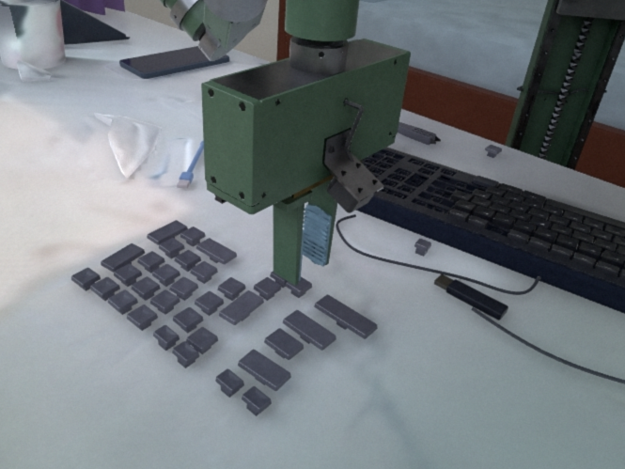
the whitish container at [15, 13] camera depth: 78.4 centimetres.
the point at [230, 371] vs the dark grey cable at [479, 301] farther: The dark grey cable at [479, 301].
sensor-to-point at [286, 82] distance: 31.8 centimetres.
the point at [286, 82] to the dark grey cable at [479, 301] straight line: 25.0 centimetres.
the black keyboard at [610, 256] z distance from camera: 49.6 centimetres.
